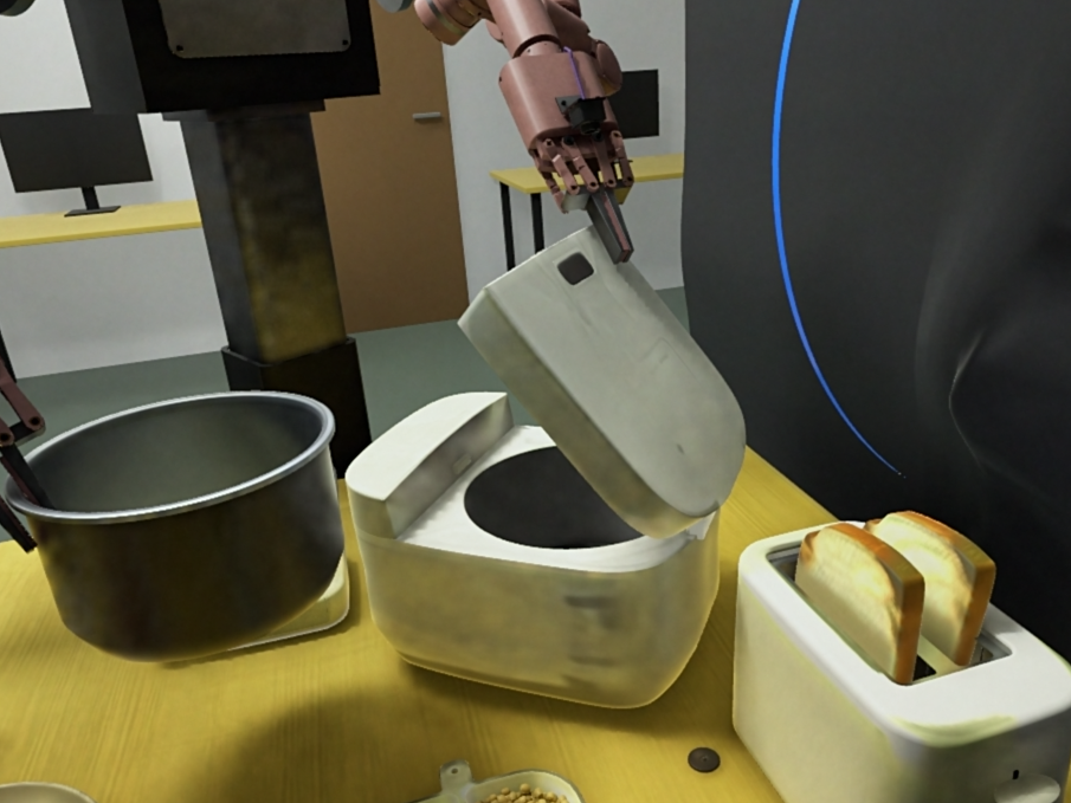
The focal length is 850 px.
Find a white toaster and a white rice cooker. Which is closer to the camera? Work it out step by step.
White toaster: at (957, 751), depth: about 44.5 cm
White rice cooker: at (571, 532), depth: about 87.2 cm
Compare the depths: 44.5 < 87.2
Closer: white toaster
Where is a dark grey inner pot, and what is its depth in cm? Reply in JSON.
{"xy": [166, 522], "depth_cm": 49.7}
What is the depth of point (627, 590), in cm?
62.8
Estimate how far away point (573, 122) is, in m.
0.721
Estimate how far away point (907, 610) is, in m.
0.502
